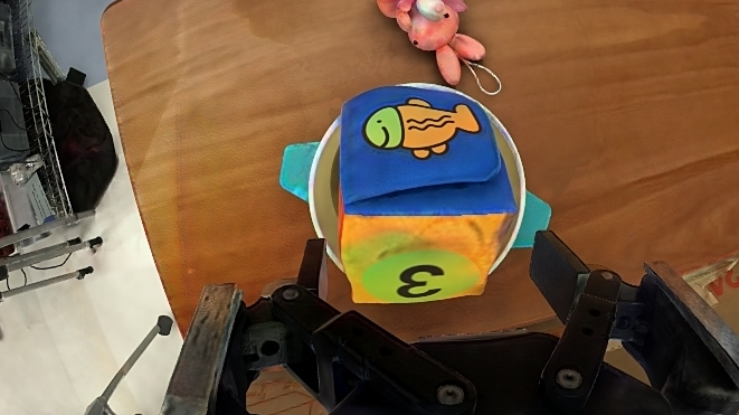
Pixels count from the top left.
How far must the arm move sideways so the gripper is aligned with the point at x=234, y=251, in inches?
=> left by 4.9
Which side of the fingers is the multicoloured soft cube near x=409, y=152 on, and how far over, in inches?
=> left by 0.3
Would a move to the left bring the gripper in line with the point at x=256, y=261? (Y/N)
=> Y
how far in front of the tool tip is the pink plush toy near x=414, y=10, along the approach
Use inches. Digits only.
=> 4.5
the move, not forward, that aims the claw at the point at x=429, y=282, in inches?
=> right by 0.2 / down by 1.3
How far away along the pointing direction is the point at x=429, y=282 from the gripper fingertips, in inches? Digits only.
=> 0.7
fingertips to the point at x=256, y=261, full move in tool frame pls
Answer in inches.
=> left by 4.2 / down by 3.0 / forward by 4.4
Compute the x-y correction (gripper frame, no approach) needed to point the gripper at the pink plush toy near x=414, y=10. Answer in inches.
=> right by 0.2 / up by 4.1
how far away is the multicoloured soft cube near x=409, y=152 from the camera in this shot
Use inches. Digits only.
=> 6.6
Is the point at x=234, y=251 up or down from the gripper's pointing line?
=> down
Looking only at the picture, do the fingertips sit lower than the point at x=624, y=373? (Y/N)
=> N
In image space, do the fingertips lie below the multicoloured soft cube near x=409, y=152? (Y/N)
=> Y
